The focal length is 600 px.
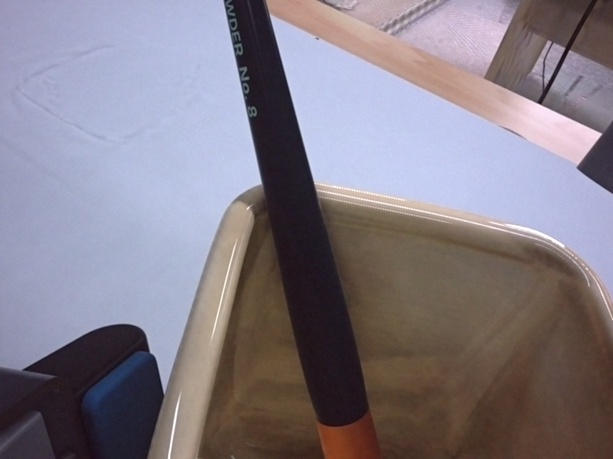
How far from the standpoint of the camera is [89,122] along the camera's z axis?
1.024 ft

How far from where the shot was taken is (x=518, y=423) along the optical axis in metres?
0.142

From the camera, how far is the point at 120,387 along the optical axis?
4.32 inches

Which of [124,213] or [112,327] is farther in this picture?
[124,213]

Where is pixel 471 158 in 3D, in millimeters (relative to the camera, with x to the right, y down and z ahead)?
(100, -43, 367)

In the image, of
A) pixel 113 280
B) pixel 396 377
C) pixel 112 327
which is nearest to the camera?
pixel 112 327

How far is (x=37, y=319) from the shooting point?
8.84 inches

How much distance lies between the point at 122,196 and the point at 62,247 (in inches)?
1.57

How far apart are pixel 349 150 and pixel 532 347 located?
21.8cm

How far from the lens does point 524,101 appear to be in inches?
18.98

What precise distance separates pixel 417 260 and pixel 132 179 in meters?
0.189

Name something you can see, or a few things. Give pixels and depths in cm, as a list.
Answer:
- makeup brush (278, 121): 11.0 cm

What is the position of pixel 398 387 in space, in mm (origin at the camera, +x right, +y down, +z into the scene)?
(26, 45, 173)

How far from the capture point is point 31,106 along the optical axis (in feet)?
1.021

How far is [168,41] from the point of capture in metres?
0.387

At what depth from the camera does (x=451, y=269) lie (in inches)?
5.45

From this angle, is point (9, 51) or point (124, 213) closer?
point (124, 213)

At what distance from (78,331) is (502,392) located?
0.152 metres
